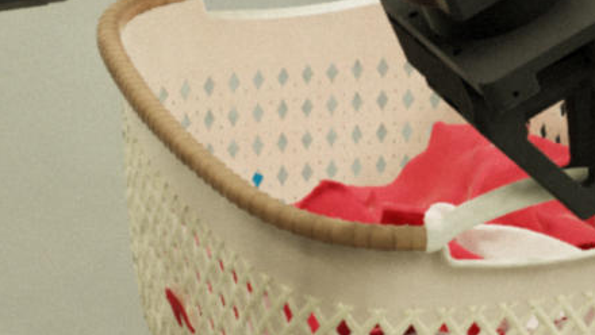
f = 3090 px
Looking at the spot at pixel (503, 288) and the spot at pixel (298, 92), the one further back is the spot at pixel (298, 92).
Looking through the camera, the spot at pixel (403, 296) is about 1.20 meters away.
In this image, the depth of the laundry basket located at (165, 165) is roughly 1.30 meters.
Along the camera's viewing axis, the spot at pixel (582, 149) is 1.19 meters out.
The 3D distance between the laundry basket located at (165, 165) and the spot at pixel (225, 203) comes to 0.07 meters.
